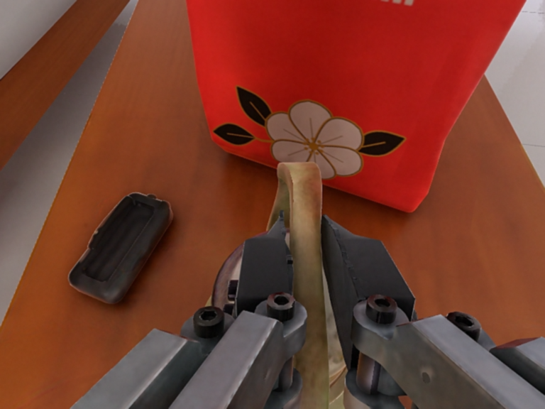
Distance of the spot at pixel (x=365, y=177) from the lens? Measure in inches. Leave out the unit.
14
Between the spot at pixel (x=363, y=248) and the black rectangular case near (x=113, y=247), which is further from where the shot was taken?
black rectangular case near (x=113, y=247)
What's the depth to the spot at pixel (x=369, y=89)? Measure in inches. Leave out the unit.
11
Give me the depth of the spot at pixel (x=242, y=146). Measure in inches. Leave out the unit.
15
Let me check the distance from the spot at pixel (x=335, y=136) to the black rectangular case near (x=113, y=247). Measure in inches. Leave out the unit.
9
